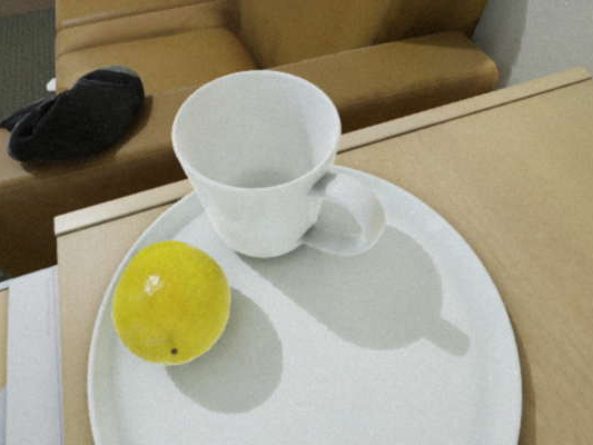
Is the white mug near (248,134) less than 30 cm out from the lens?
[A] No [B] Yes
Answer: B
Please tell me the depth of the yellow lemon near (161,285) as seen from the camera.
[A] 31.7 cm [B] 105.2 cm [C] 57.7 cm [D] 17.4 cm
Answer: D
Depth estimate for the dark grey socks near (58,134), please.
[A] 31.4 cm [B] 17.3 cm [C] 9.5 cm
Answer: A
